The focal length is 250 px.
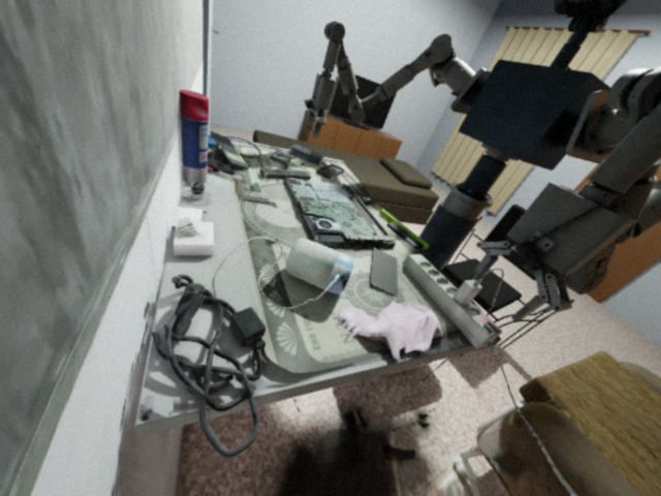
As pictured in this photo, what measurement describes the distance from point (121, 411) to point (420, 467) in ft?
3.730

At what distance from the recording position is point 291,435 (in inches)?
36.44

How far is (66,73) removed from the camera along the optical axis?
0.471 ft

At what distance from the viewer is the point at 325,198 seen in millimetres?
783

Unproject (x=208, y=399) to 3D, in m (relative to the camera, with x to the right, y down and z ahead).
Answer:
(-0.133, 0.164, 0.274)

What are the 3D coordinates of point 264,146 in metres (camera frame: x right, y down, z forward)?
(-0.271, -0.420, 1.041)

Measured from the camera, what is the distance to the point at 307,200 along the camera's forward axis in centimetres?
71.6

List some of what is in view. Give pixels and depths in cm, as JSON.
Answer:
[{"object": "pink cloth", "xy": [396, 323], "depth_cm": 43.4}, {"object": "open black laptop", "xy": [339, 216], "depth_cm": 70.8}, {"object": "bundled black cord", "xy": [248, 319], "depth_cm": 36.2}, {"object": "spray can", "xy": [196, 118], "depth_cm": 55.8}, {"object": "charger plug", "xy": [470, 290], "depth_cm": 50.4}]

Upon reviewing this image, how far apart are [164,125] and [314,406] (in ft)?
3.499

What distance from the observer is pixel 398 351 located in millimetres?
411

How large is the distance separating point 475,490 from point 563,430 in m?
0.540

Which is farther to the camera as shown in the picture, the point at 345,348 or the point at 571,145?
the point at 571,145

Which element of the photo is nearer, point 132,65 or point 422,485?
point 132,65

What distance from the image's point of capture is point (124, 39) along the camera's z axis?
22.3 centimetres

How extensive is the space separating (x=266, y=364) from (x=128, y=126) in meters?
0.313

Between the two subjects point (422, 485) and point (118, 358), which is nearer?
point (118, 358)

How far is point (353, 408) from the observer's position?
3.501ft

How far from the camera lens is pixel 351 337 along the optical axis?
16.53 inches
